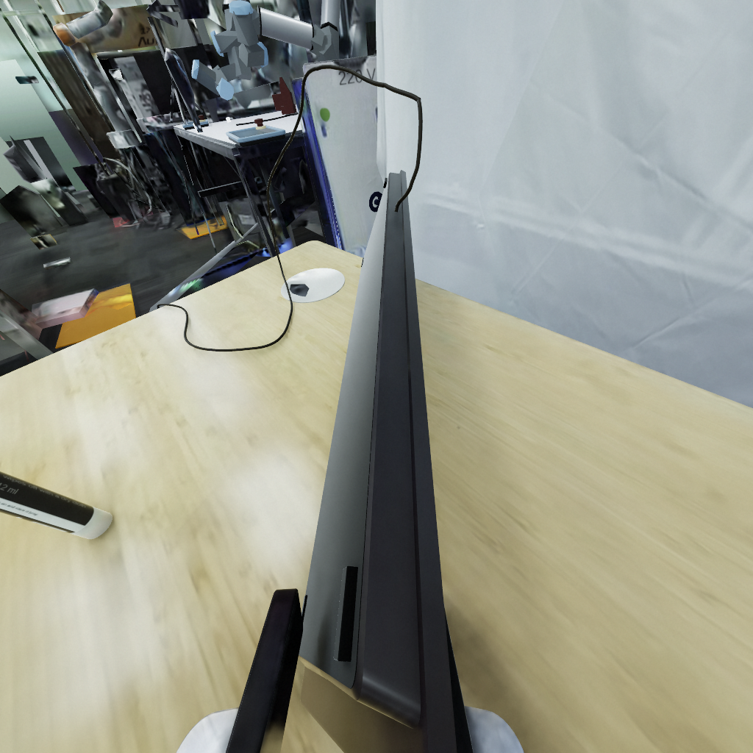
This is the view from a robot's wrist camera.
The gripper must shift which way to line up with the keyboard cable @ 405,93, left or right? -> right
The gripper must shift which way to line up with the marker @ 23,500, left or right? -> left
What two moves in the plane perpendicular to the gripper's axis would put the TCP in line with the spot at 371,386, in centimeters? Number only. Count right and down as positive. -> 0.4, -6.0
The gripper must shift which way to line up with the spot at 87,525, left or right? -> left
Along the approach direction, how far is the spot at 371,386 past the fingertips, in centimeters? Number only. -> 4.6
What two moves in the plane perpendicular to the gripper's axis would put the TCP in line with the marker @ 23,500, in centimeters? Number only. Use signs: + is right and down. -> -19.5, 1.7
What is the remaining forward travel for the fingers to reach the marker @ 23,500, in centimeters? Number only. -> 6.3
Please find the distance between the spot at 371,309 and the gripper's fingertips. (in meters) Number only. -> 0.146
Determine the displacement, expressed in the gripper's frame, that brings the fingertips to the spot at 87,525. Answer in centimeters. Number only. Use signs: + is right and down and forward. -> -19.0, 5.6, 8.2
